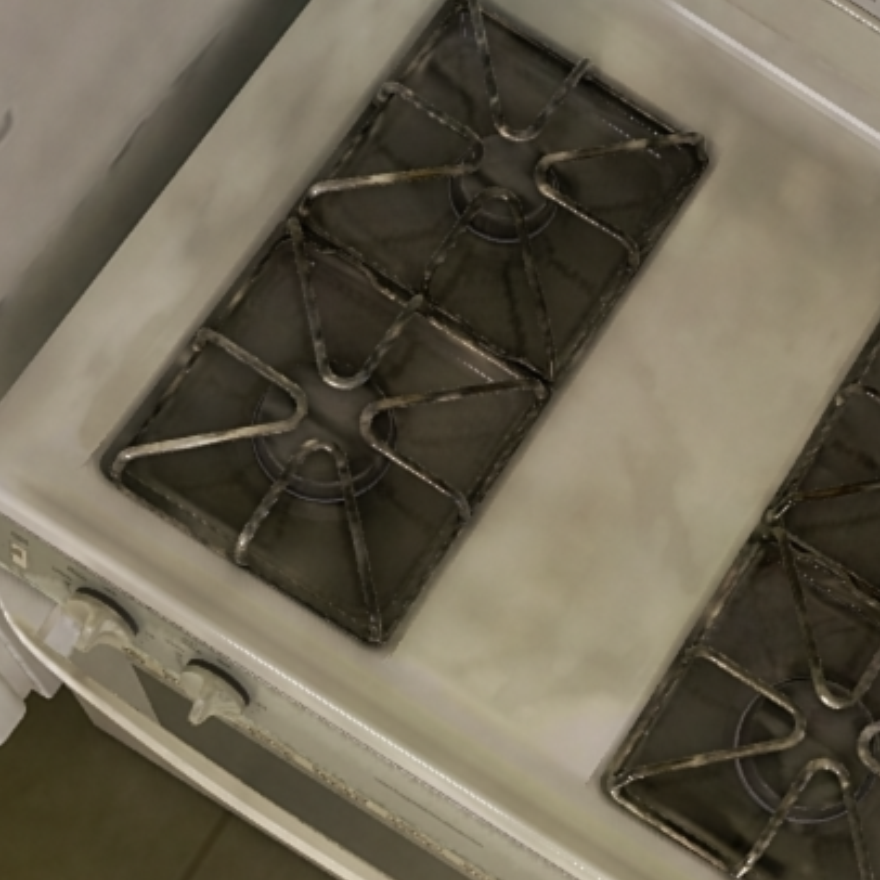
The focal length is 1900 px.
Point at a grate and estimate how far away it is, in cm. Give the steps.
Pixel: (475, 7)
Edges: (377, 93), (636, 270)
Apparent span = √((636 − 377)² + (270 − 93)²) = 314 px
Real span ≈ 22.0 cm
Depth = focal length × real span ÷ apparent span = 1900 × 22.0 ÷ 314 = 133.1 cm
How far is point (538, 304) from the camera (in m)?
1.296
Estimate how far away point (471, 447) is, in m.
1.324
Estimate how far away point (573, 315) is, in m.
1.359
